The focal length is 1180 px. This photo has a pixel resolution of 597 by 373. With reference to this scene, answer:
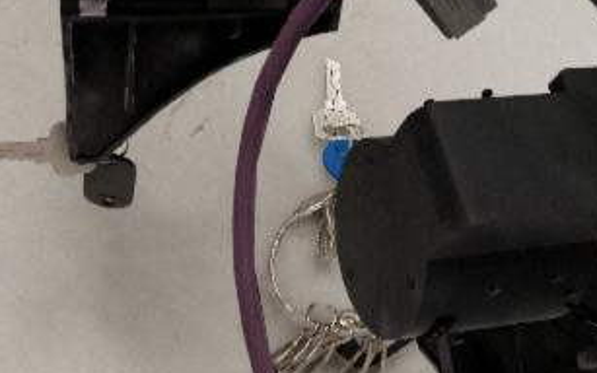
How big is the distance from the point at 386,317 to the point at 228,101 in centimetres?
30.6

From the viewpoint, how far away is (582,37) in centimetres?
66.5

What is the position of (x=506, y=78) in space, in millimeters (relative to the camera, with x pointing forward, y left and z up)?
(644, -113, 59)

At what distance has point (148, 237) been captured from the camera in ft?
1.870

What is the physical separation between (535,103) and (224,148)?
1.007 ft

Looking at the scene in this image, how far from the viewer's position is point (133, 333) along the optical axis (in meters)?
0.546

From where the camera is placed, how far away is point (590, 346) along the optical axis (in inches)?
14.71

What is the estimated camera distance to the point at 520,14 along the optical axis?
0.666 metres

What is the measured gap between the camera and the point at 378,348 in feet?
1.772

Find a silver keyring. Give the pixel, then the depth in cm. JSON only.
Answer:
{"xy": [312, 352], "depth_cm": 53.7}

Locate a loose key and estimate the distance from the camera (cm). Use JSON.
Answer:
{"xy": [102, 189], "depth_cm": 51.6}

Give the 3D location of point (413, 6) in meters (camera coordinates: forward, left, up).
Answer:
(0.658, -0.064, 0.100)

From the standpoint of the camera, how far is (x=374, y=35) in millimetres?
645

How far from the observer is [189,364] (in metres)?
0.543

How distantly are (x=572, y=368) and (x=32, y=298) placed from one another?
26.9 cm

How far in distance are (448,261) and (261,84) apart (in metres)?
0.077
